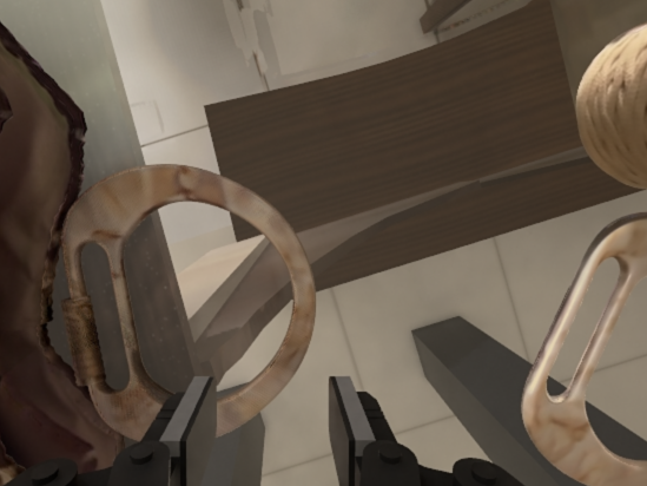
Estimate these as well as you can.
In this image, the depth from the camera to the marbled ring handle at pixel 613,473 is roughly 0.251 m.
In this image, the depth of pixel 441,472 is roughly 0.095 m.
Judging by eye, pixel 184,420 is 0.101 m from the camera.
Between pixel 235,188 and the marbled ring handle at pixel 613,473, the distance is 0.275 m.
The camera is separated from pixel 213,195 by 0.206 m.
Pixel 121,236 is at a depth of 0.201 m.
